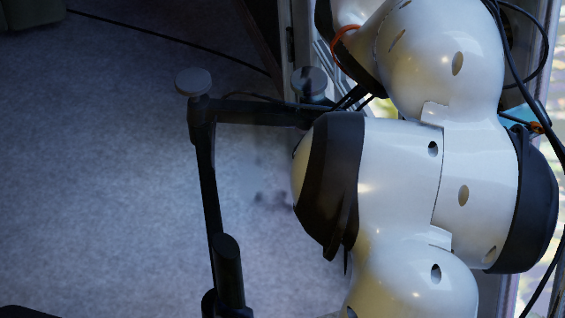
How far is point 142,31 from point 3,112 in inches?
18.53

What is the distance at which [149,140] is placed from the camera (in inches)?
113.66

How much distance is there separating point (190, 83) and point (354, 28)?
1.068 feet

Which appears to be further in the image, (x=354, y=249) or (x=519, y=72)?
(x=519, y=72)

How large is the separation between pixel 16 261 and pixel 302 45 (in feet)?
2.787

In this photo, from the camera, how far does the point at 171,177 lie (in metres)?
2.790

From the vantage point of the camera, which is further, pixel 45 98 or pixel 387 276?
pixel 45 98

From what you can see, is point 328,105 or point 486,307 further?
point 486,307

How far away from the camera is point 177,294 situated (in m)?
2.532

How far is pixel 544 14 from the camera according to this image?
1.396 m

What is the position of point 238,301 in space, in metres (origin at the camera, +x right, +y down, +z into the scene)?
(-0.047, 0.154, 1.199)

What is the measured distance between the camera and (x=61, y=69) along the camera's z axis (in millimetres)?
3107

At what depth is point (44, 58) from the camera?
10.312ft

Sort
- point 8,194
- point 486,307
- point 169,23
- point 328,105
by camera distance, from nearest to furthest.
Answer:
point 328,105
point 486,307
point 8,194
point 169,23

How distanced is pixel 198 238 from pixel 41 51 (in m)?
0.867

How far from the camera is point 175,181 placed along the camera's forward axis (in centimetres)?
278.0

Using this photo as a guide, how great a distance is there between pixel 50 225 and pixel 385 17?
1872 millimetres

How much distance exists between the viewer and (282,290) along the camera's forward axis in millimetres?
2524

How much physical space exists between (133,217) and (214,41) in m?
0.680

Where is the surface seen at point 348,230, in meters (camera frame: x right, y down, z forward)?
(0.051, 0.055, 0.851)

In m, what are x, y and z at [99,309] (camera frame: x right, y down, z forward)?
(-0.416, 0.342, 2.515)

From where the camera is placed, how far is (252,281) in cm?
254.6

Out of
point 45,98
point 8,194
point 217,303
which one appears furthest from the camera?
point 45,98
